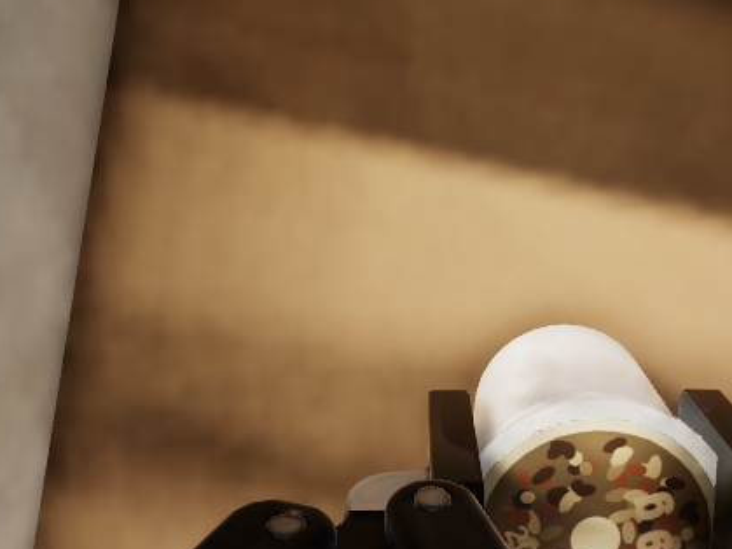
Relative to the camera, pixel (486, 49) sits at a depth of 18 cm.
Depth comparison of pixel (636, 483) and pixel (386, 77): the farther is pixel (386, 77).
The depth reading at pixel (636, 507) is 14 cm.
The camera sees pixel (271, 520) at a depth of 12 cm.
